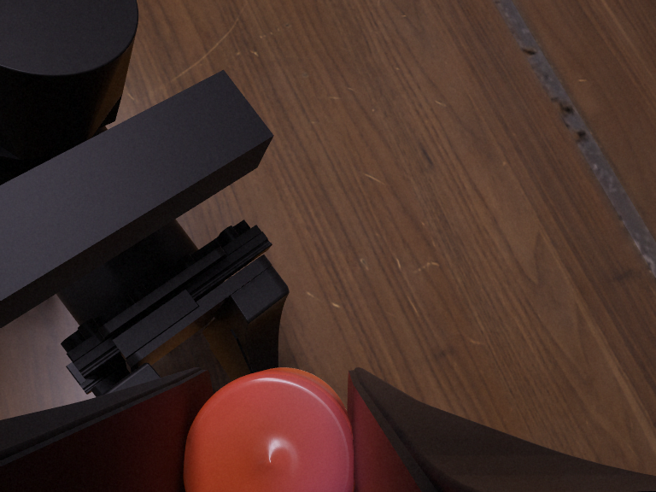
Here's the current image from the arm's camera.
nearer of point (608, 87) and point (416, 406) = Point (416, 406)
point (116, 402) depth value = 2.5 inches
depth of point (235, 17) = 16.5 inches
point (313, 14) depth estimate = 17.1 inches
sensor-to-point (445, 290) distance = 14.8 inches
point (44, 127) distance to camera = 7.0 inches
